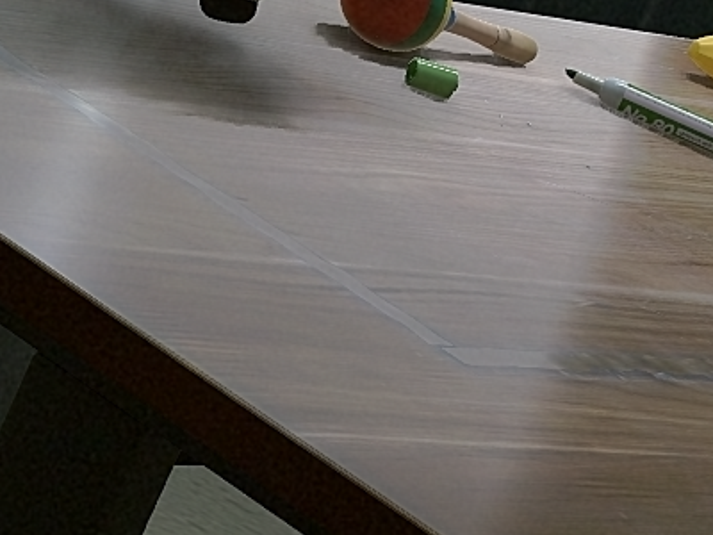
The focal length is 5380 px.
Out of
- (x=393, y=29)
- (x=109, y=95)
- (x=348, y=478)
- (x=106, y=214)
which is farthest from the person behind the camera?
(x=393, y=29)

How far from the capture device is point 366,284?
8.062 feet

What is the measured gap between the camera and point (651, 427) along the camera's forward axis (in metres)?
2.44

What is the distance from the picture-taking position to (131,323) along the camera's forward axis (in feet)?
7.32

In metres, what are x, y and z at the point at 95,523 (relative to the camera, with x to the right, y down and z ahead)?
(-0.112, 0.109, 2.300)

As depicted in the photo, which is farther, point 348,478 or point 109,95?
point 109,95

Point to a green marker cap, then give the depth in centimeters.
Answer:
(434, 81), 288.7 centimeters

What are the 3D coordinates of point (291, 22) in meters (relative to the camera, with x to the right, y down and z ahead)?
(-0.035, -0.133, 2.915)

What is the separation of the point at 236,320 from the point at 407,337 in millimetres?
121

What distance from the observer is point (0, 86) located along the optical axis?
2.51 m

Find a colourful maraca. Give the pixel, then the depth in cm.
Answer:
(378,11), 291.4 cm

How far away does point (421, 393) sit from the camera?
232.4 centimetres

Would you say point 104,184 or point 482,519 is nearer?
point 482,519

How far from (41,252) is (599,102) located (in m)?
0.85

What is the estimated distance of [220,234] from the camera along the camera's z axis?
2428 mm

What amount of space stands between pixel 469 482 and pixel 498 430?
0.318 ft

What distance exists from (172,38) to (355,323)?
0.41m

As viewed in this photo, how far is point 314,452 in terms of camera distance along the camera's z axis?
217.2 centimetres

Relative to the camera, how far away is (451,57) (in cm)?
300.9
